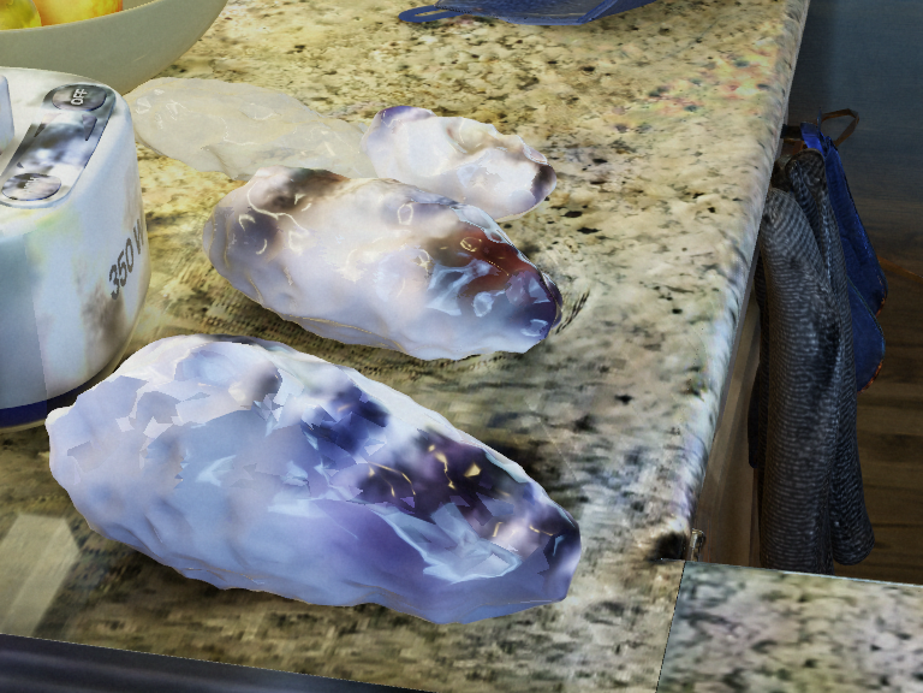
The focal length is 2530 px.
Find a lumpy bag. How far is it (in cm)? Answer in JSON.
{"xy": [347, 471], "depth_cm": 111.2}
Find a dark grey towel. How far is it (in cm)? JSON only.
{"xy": [837, 523], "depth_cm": 186.0}
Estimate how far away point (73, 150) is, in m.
1.272
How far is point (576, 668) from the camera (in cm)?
111.3
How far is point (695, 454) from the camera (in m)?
1.263
